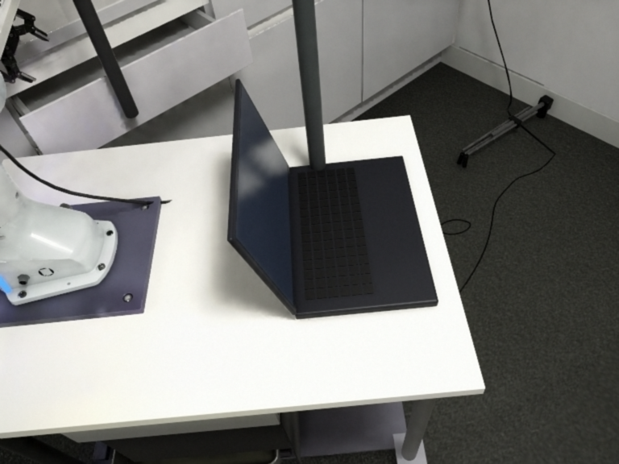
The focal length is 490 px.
Operator: Is the gap between the camera and pixel x=60, y=374 smaller than 2m? (yes/no)
Robot: Yes.
Operator: How far back from the lens is the laptop at pixel x=353, y=253, in m?
Robot: 0.85m.
Operator: Give me the range from the camera to pixel x=383, y=41. Answer in m.
Robot: 1.98m.
Operator: From the camera's point of view, which is nearer: pixel x=494, y=14 or pixel x=574, y=435?
Robot: Pixel x=574, y=435.
Operator: Give the depth of pixel x=431, y=105 relative to the camera. Answer in m.
Robot: 2.26m.
Operator: Need the closer of pixel x=172, y=433 and pixel x=560, y=180 to the camera.
Robot: Pixel x=172, y=433.
Operator: Estimate how far pixel x=494, y=14 lies from the laptop at pixel x=353, y=253 in the physical scene. Answer in m.
Robot: 1.74m.
